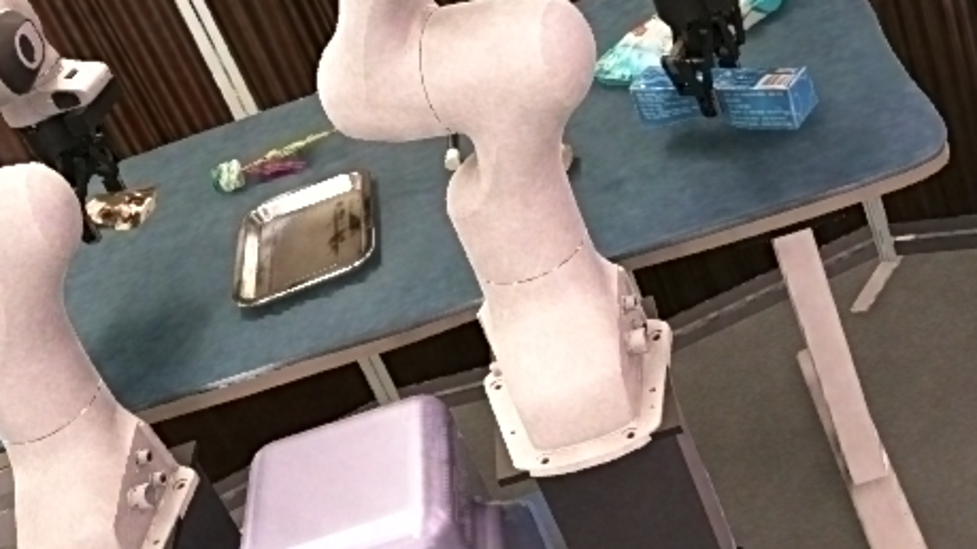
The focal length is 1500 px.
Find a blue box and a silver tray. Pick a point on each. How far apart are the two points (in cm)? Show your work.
Blue box: at (752, 98), depth ≈ 159.5 cm
Silver tray: at (290, 226), depth ≈ 190.7 cm
Difference in the image plane ≈ 54.3 cm
Depth difference = 190.7 - 159.5 = 31.2 cm
Straight-line distance = √(difference in the image plane² + depth difference²) = √(54.3² + 31.2²) = 62.6 cm
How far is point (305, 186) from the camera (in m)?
1.946
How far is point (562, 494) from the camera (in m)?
1.436
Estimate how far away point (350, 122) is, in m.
1.303
